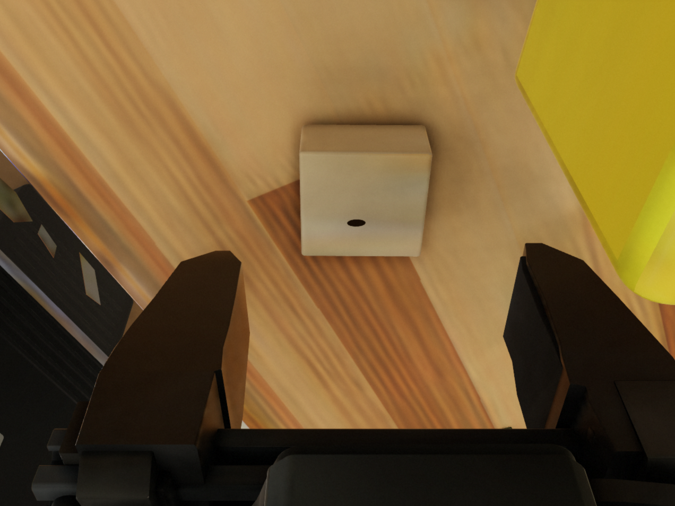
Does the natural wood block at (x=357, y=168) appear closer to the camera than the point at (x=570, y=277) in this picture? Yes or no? No
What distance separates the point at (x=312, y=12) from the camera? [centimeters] 14.2 centimeters
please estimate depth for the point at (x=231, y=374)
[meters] 0.107 meters
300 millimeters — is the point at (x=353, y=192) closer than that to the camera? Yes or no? Yes
